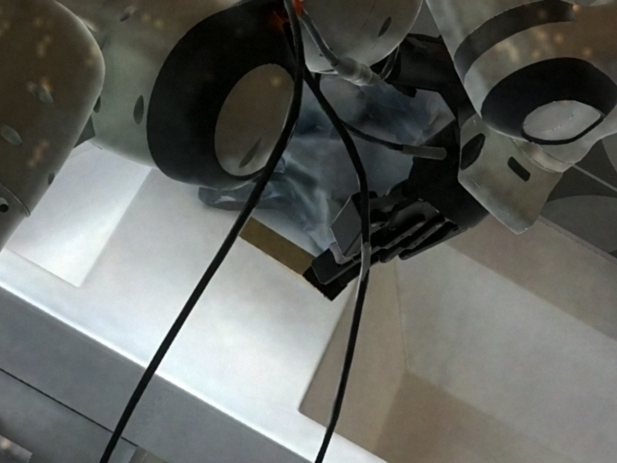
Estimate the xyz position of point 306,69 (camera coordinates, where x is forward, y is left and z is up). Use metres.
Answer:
(1.697, 0.001, 0.094)

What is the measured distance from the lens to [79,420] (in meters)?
2.27

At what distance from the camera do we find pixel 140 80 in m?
1.69

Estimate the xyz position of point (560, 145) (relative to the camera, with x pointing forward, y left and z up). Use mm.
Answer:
(2114, -182, 62)

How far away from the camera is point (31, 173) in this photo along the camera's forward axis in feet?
5.39

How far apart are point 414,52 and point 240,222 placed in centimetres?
52.4

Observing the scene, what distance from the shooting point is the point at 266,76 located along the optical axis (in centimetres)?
168.3

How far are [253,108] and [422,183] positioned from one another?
0.50 meters

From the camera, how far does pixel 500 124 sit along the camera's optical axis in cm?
203.3

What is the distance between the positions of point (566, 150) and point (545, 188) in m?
0.03

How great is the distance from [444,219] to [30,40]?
2.104 ft

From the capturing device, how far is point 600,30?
2.03 m

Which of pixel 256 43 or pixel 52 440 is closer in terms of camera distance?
pixel 256 43

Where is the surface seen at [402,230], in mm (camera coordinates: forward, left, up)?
(2198, -71, 1)

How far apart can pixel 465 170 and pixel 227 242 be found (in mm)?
465

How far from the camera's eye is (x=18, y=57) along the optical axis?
1.63 meters

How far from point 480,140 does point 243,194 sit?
1.305 ft

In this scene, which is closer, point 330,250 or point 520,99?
point 520,99

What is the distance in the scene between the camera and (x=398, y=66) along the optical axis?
2.13 meters

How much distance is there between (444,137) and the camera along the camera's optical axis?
7.101ft

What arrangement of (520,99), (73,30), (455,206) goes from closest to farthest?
(73,30) → (520,99) → (455,206)

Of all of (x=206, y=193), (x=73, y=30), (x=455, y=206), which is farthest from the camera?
(x=206, y=193)

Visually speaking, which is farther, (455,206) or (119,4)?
(455,206)
